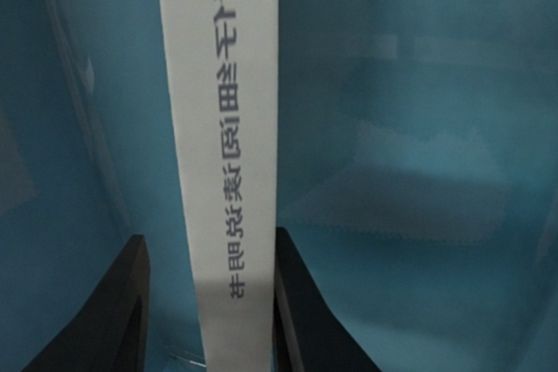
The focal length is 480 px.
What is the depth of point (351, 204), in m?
0.160
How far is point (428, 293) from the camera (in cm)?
16.9
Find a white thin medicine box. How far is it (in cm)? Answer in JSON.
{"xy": [230, 105], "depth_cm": 7.5}
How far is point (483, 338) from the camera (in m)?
0.171
